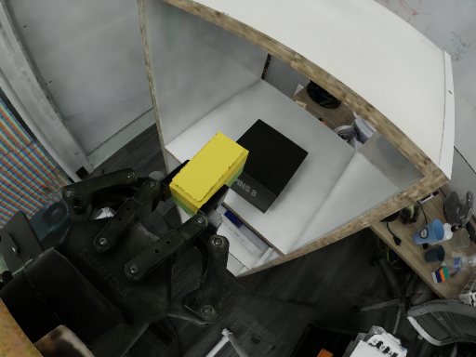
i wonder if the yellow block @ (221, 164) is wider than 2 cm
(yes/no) yes
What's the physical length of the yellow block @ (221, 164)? 6.5 cm
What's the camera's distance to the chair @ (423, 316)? 81.3 cm
